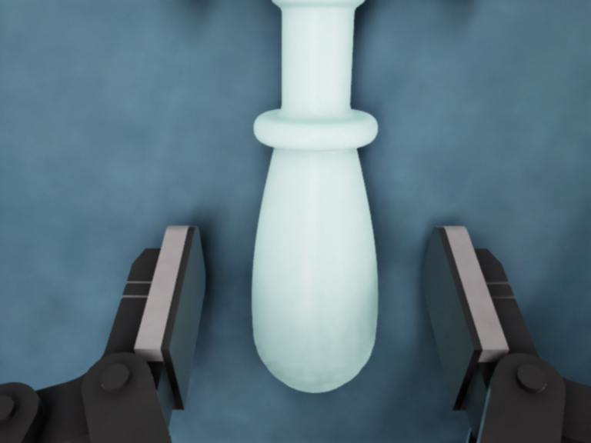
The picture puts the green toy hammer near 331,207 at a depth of twelve centimetres.
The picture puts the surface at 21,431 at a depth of nine centimetres.
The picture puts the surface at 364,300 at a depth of twelve centimetres.
